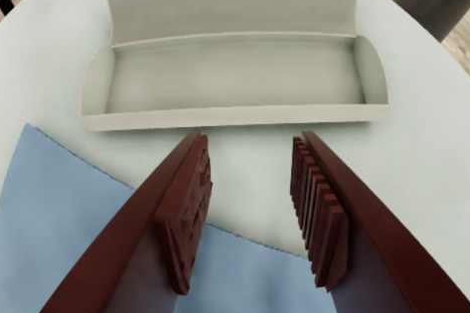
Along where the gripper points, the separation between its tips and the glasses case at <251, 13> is 71 millimetres.
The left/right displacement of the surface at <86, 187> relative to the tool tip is 81 millimetres to the left.
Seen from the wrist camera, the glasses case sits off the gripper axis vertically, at 60 millimetres up.
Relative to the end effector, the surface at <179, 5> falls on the left.
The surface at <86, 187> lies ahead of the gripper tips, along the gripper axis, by 17 millimetres.
